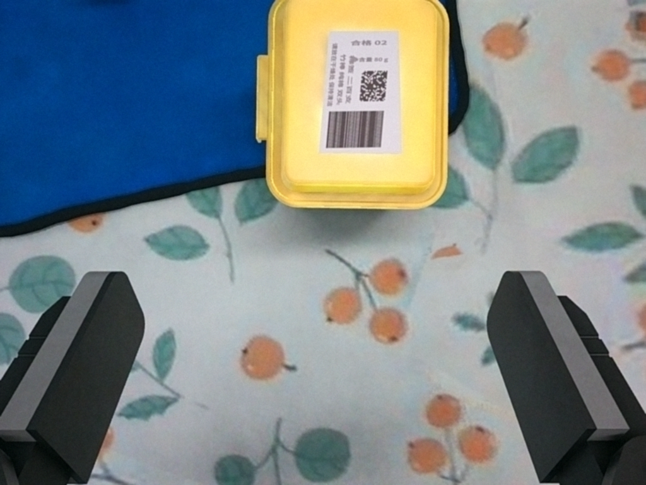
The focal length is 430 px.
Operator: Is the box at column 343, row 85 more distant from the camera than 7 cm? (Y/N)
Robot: Y
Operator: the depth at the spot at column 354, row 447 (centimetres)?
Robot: Somewhere near 24.1 cm.
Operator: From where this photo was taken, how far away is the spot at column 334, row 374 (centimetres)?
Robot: Around 24.1 cm.
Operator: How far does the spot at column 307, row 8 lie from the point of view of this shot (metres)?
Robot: About 0.166 m.
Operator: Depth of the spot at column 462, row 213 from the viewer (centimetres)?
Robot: The spot at column 462, row 213 sits about 24.4 cm away.
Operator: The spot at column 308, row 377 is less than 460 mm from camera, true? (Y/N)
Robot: Y
